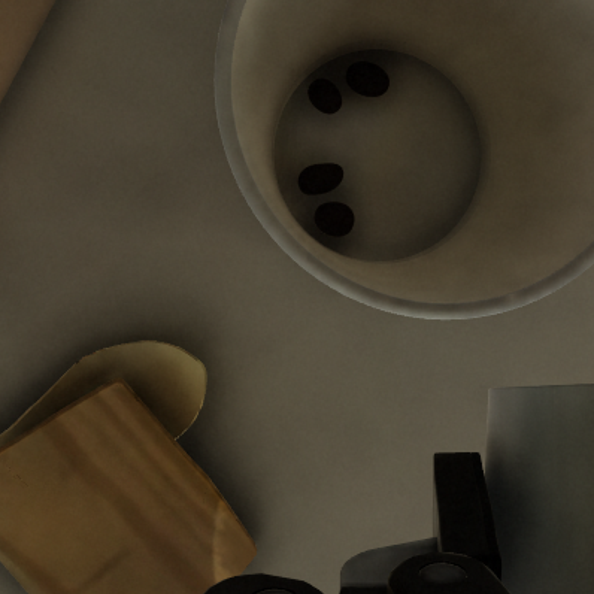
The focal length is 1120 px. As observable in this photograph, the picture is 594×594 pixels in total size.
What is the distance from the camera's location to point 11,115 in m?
0.325

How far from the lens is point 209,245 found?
1.077ft

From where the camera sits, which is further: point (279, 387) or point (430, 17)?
point (279, 387)

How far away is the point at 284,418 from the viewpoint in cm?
32.9

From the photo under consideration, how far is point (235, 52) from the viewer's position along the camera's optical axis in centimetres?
22.0

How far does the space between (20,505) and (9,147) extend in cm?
10.0

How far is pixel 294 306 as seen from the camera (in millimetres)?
329

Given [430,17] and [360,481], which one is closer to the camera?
[430,17]

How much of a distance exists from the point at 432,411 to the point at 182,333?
0.077 metres

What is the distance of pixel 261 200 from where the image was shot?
215 millimetres

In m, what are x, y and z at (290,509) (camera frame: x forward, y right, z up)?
(0.329, -0.002, -0.063)

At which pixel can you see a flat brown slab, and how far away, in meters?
[120,488], 0.313 meters

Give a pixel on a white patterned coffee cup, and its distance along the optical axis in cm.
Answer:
[530,61], 27.7 cm

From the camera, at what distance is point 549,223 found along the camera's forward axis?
0.829 feet

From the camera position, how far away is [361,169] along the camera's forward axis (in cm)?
32.4

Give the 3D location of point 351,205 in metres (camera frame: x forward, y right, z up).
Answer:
(0.324, 0.016, 0.026)

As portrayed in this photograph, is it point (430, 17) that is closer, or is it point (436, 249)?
point (430, 17)

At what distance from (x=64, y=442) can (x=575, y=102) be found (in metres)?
0.161

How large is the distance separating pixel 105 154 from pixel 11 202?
30 mm
